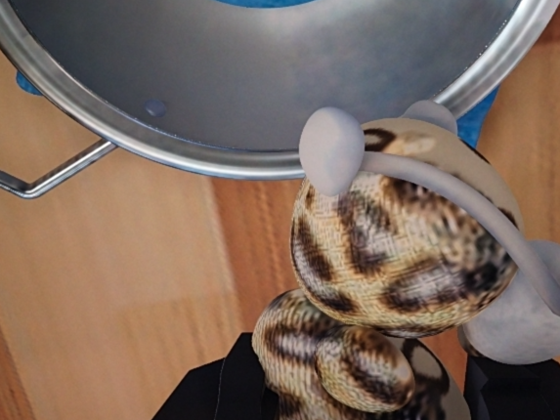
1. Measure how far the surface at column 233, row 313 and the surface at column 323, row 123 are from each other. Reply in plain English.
Going straight from the surface at column 233, row 313 to the surface at column 323, row 123 covers 127 mm.
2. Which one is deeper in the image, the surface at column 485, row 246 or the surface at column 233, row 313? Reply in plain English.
Of the pair the surface at column 233, row 313 and the surface at column 485, row 246, the one farther out is the surface at column 233, row 313.
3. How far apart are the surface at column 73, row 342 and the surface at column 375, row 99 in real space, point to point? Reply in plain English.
The surface at column 73, row 342 and the surface at column 375, row 99 are 105 mm apart.
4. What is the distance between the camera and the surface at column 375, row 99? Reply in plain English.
The distance from the camera to the surface at column 375, row 99 comes out to 157 mm.
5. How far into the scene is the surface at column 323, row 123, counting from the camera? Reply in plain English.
The surface at column 323, row 123 appears at a camera distance of 92 mm.
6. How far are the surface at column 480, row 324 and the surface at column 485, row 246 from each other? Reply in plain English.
The surface at column 480, row 324 and the surface at column 485, row 246 sit about 13 mm from each other.
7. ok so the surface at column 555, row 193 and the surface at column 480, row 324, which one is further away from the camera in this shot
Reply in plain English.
Looking at the surface at column 555, row 193 and the surface at column 480, row 324, the one further back is the surface at column 555, row 193.
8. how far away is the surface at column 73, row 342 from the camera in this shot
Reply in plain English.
The surface at column 73, row 342 is at a depth of 217 mm.
